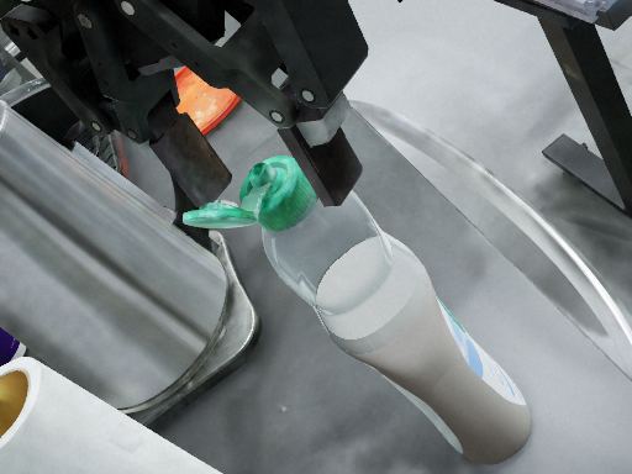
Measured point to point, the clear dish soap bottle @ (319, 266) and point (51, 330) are 29.4 centimeters apart.
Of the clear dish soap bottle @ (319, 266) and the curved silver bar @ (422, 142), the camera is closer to the clear dish soap bottle.
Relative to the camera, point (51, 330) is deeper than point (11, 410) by 15.6 centimeters.
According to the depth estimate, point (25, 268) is 49.3 centimeters from the camera.
